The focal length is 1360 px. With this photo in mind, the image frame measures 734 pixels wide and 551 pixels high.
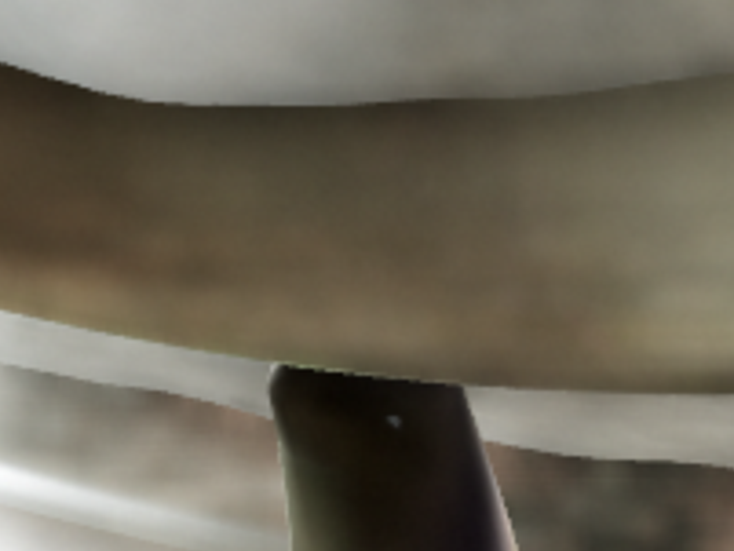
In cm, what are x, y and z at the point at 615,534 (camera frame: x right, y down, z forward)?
(2.4, 2.5, 13.2)

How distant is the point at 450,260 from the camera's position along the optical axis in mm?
74

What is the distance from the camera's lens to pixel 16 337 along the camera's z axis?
13.5 centimetres

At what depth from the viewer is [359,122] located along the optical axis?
0.254ft

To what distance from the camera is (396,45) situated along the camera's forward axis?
0.071 m

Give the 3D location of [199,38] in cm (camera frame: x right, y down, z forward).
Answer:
(-0.9, -1.3, 7.3)

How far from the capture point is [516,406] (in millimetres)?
122

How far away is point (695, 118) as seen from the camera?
6.8 centimetres

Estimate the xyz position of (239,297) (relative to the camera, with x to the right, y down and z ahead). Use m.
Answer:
(-0.007, 0.001, 0.078)

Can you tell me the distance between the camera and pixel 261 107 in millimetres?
79

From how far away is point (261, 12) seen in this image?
0.070m

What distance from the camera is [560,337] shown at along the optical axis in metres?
0.070
